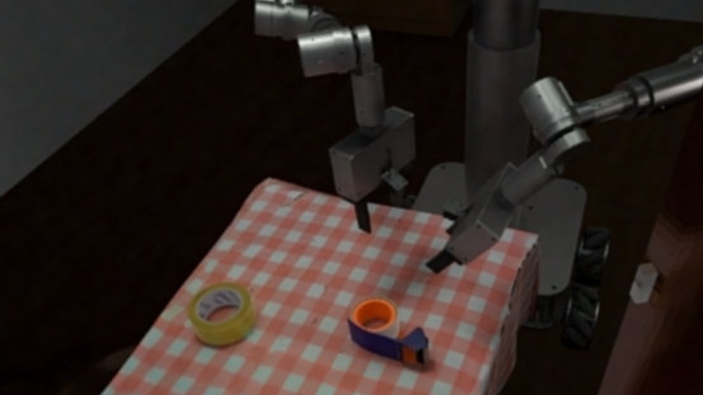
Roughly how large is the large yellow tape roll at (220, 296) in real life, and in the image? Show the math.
Physical size ≈ 10.7 cm
Opposite edges: (194, 327), (251, 298)
Apparent size = √((251 - 194)² + (327 - 298)²) = 64 px
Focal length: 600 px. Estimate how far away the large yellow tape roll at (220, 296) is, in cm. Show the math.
Distance from the camera = focal length × physical size / apparent size = 600 × 10.7 / 64 = 100.3 cm
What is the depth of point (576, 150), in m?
0.773
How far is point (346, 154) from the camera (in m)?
0.889
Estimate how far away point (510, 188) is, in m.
0.836
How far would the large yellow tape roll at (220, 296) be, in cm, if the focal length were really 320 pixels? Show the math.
Distance from the camera = focal length × physical size / apparent size = 320 × 10.7 / 64 = 53.5 cm
